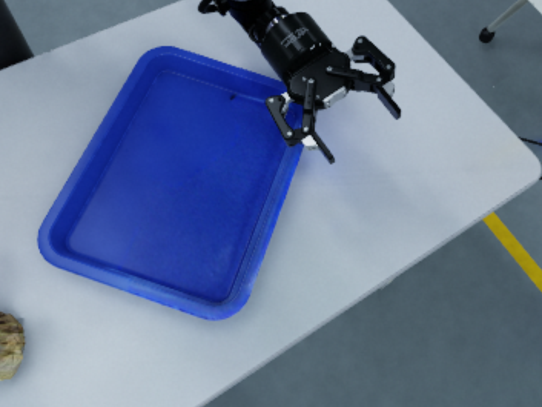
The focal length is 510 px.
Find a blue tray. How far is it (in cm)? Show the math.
Pixel: (149, 175)
Opposite edges: (87, 145), (279, 214)
Size in pixels = √((279 - 87)² + (214 - 145)²) = 204 px
Real size ≈ 29.1 cm
Depth = focal length · real size / size in pixels = 510 · 29.1 / 204 = 72.8 cm
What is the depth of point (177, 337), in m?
0.652
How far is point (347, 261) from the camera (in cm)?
71.8
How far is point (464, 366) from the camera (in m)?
1.401
